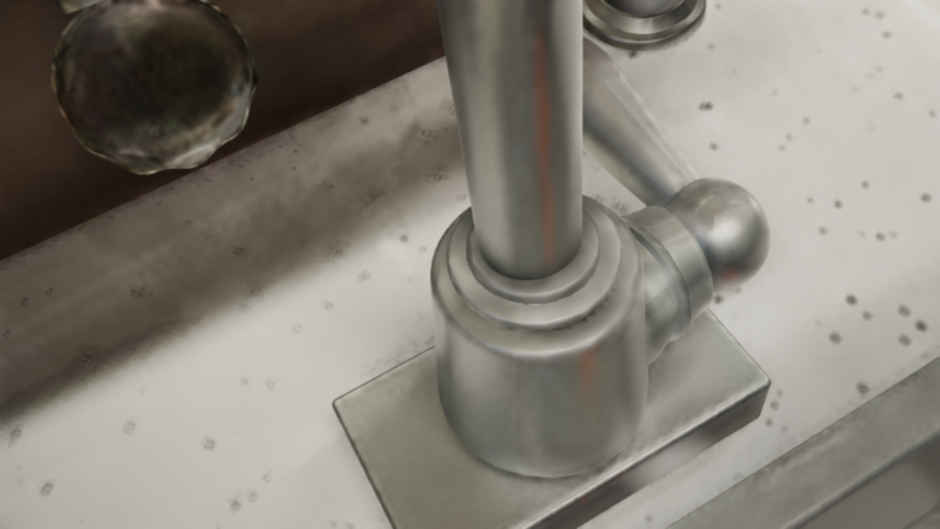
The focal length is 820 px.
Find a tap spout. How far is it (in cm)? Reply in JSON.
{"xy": [514, 61], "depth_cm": 9.9}
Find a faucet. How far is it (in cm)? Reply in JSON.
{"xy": [550, 391], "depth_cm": 14.6}
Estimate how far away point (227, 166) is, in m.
0.27
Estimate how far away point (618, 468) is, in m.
0.18
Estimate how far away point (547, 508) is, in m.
0.17
